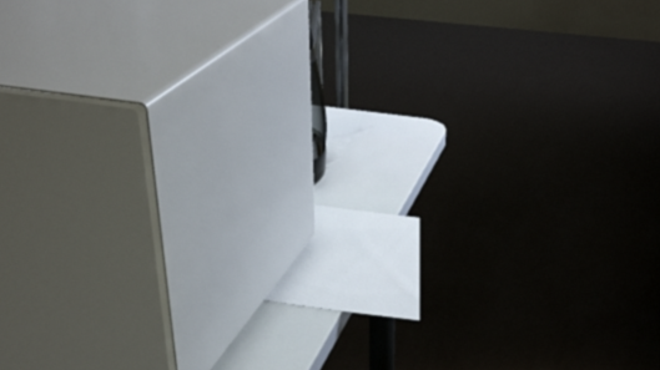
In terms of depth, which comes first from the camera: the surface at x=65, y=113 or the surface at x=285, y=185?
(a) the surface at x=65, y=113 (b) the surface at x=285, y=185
(a) the surface at x=65, y=113
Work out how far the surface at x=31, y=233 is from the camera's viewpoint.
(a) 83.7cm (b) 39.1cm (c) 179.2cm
(a) 83.7cm
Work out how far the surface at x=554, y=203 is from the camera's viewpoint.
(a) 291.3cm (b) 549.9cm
(a) 291.3cm
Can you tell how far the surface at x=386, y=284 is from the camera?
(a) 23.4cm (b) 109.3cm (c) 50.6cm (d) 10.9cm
(b) 109.3cm
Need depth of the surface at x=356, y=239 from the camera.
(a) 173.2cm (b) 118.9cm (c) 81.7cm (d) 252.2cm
(b) 118.9cm
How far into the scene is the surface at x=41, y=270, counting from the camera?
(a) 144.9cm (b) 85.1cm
(b) 85.1cm
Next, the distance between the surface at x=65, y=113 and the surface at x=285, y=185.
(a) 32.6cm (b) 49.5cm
(a) 32.6cm
